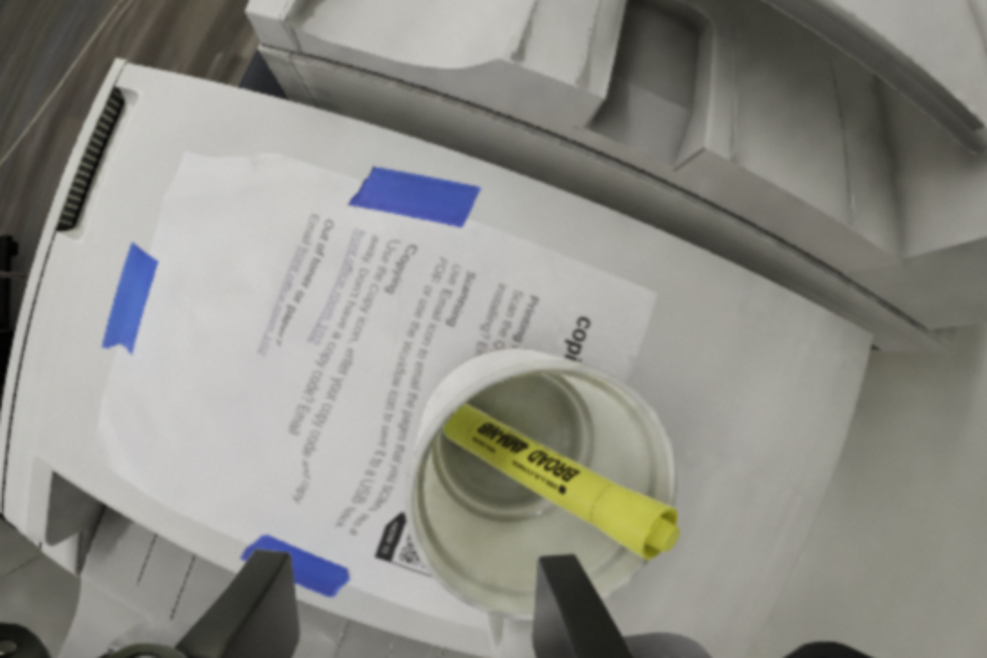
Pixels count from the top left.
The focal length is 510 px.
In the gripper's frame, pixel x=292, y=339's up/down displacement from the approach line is 4.5 cm up.
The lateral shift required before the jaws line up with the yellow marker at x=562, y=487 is 4.7 cm right.
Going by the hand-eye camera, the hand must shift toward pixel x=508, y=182 up.
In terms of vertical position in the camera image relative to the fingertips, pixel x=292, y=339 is further up.
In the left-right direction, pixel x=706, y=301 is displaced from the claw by 15.7 cm right.
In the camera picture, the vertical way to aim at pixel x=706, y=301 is up.
